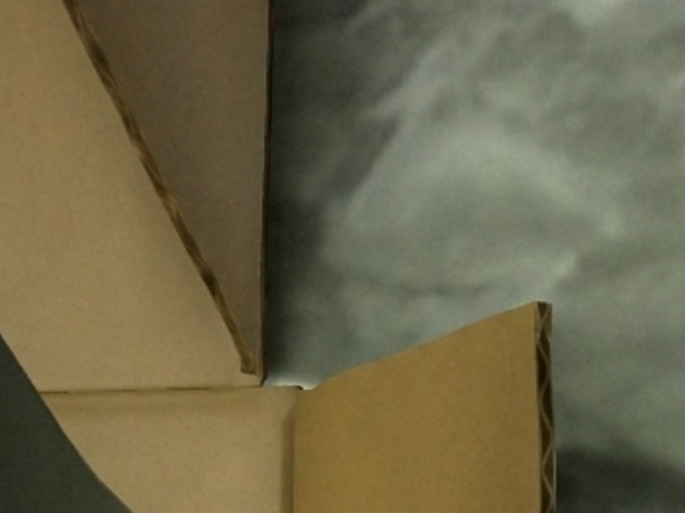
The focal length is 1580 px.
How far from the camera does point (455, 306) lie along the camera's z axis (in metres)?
0.14

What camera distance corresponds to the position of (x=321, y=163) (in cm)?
14.0

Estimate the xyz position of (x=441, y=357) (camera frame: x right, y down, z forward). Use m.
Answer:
(0.007, 0.007, 0.109)

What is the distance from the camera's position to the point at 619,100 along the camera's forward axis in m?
0.14

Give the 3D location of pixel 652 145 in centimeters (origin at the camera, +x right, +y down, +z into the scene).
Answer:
(2.7, -1.0, 13.5)

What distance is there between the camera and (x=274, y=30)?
145 millimetres

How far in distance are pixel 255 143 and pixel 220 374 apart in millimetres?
20

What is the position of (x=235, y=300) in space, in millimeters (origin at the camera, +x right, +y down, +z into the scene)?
(-9, 4, 128)

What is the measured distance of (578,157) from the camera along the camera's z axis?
13.6 centimetres

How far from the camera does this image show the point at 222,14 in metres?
0.13

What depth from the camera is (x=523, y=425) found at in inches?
3.80

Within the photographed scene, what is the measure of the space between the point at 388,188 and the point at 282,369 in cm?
1.8

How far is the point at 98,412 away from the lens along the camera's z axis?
136 mm

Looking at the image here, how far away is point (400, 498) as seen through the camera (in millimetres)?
112
